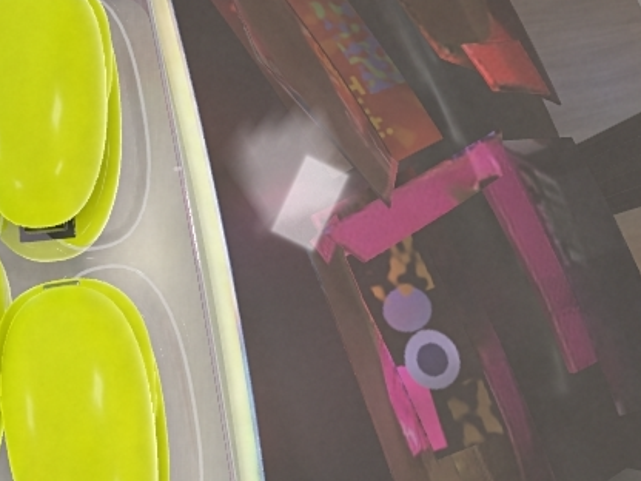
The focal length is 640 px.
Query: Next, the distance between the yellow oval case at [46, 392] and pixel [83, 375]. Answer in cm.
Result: ~0.7 cm
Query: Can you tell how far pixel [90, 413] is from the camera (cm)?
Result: ~9.5 cm
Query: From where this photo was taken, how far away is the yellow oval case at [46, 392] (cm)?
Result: ~9.4 cm
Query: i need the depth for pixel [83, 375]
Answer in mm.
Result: ~96 mm
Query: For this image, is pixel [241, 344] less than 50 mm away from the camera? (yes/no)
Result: no
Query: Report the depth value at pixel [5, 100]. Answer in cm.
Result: ~10.0 cm
